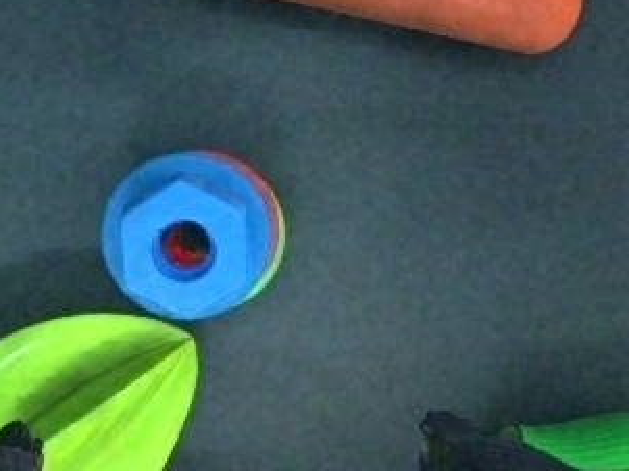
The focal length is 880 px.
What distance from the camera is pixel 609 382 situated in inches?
8.86

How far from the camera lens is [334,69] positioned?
202mm

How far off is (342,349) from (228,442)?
0.123 ft

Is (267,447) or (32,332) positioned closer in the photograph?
(32,332)

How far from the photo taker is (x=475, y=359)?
0.22m

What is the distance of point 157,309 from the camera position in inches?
7.06

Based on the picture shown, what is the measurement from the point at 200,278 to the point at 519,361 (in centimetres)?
9.2

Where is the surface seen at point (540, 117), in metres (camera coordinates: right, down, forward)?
(0.051, -0.027, 0.209)

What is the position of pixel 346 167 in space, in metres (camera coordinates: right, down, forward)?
(0.007, -0.016, 0.207)

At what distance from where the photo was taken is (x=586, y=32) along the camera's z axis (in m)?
0.21

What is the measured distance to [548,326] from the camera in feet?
0.72

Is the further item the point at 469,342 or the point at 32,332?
the point at 469,342

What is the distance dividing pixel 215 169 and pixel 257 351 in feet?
0.19

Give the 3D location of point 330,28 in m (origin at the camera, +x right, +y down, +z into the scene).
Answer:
(0.003, -0.046, 0.200)

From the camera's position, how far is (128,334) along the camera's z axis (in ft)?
0.62

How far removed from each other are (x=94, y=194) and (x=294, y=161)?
47mm

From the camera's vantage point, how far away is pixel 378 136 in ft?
0.68

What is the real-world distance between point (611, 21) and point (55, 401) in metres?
0.15

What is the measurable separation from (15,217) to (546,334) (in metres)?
0.13

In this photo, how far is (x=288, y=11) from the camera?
198 mm

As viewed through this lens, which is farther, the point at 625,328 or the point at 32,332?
the point at 625,328
